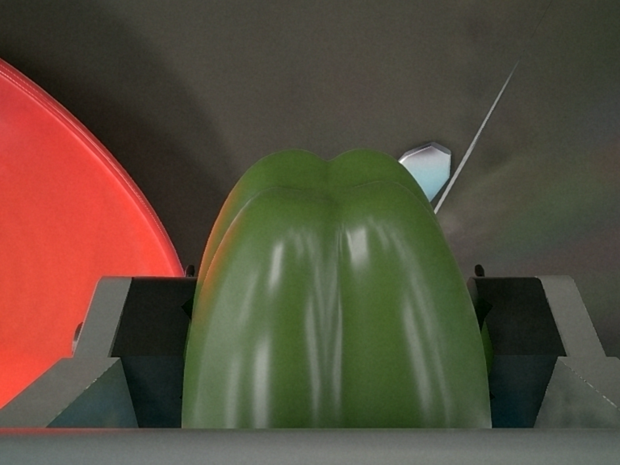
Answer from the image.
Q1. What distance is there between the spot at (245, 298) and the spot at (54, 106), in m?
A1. 0.086 metres.

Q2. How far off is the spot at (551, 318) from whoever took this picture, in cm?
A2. 9.6 centimetres.

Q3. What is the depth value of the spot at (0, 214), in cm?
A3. 18.7 centimetres.

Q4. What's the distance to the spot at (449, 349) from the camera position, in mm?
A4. 80 millimetres.

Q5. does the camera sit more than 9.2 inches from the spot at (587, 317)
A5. No.

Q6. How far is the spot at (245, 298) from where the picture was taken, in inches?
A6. 3.0 inches.

